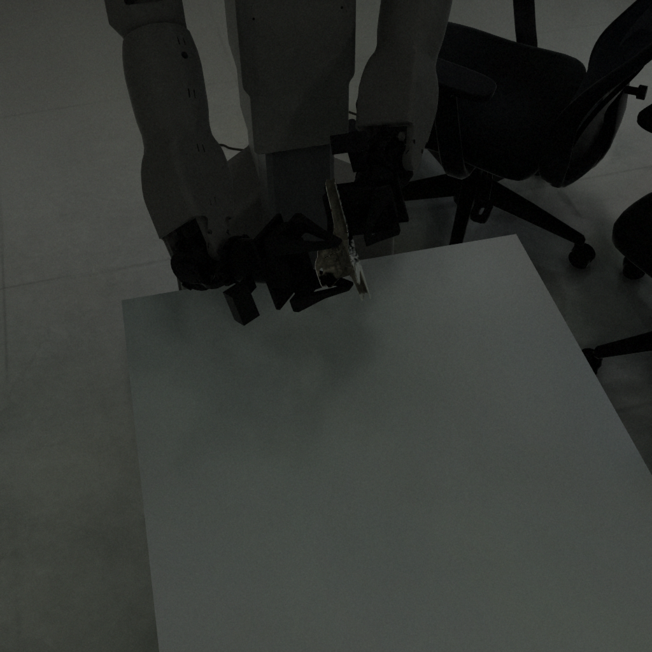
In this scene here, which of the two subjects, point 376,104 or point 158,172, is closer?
point 158,172

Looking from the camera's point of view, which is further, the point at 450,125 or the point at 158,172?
the point at 450,125

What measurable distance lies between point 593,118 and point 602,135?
16.4 centimetres

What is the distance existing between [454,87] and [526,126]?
290mm

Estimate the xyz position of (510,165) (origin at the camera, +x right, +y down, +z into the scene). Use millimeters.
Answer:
(419, -363, 2030)

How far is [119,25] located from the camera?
1.221m

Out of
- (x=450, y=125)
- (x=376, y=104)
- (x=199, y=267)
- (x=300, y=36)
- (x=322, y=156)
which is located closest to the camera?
(x=199, y=267)

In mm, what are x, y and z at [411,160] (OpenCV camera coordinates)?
(120, -232, 1251)

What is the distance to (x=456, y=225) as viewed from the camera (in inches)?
90.29

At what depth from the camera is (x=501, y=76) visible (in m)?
2.218

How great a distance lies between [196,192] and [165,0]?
0.278 meters

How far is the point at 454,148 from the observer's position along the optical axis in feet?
6.602

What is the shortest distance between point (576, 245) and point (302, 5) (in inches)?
48.58

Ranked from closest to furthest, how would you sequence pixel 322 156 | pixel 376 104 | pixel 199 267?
pixel 199 267 < pixel 376 104 < pixel 322 156

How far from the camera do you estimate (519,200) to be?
2.345 m

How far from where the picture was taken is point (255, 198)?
6.101 ft

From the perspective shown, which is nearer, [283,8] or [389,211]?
[389,211]

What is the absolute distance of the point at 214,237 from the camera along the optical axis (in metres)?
1.152

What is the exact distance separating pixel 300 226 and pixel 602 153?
4.192 ft

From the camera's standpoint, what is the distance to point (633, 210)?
183.1cm

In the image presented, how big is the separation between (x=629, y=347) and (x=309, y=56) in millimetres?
1070

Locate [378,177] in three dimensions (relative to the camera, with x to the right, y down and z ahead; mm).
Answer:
(70, -197, 1193)

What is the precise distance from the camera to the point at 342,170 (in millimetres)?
2015
